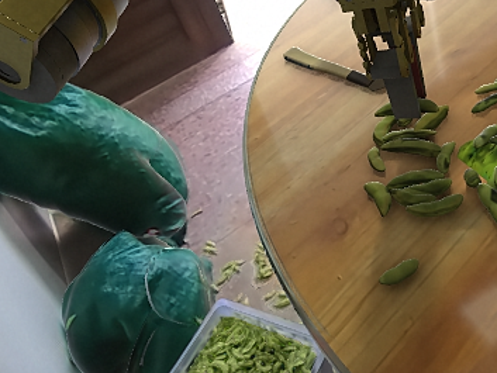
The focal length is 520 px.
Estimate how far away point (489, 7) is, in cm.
64.4
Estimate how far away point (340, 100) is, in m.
0.582
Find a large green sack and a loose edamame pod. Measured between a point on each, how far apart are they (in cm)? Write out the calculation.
Large green sack: pixel (76, 173), depth ≈ 141.9 cm
Loose edamame pod: pixel (451, 206), depth ≈ 41.3 cm
Gap in the image plane ≈ 76.1 cm
Depth gap = 141.9 - 41.3 = 100.6 cm
Distance = √(gap in the image plane² + depth gap²) = √(76.1² + 100.6²) = 126.1 cm
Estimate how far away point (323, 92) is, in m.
0.605
